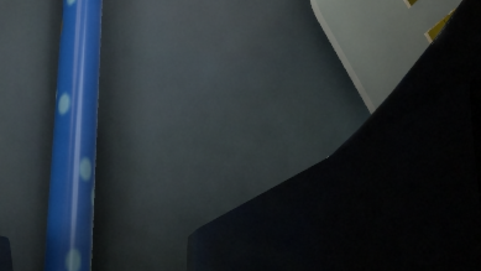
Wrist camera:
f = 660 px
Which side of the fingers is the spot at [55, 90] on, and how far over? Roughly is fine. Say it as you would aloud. left: one centimetre
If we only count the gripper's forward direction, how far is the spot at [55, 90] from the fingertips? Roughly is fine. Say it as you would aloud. three centimetres
